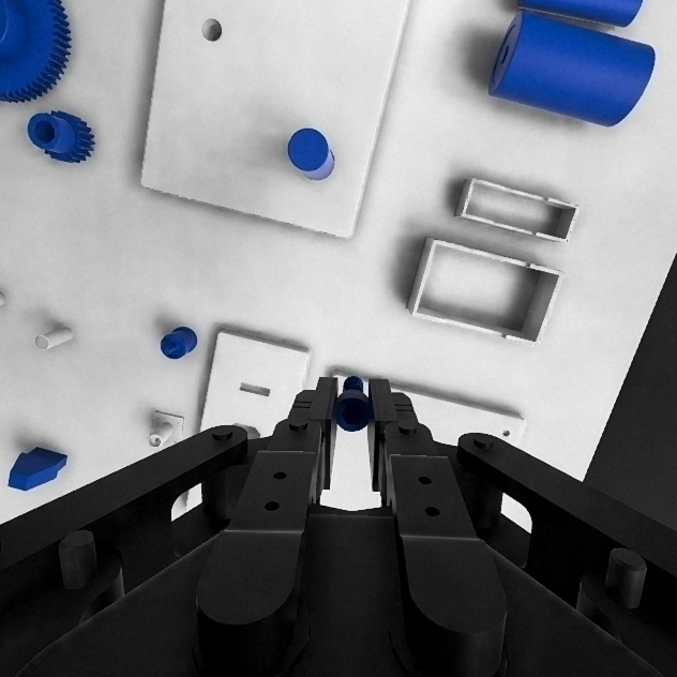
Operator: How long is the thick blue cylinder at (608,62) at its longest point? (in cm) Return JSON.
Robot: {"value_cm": 6.3}
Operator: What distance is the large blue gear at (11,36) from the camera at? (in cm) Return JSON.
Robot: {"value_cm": 19.0}
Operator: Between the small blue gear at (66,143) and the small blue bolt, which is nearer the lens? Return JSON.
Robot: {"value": "small blue bolt"}
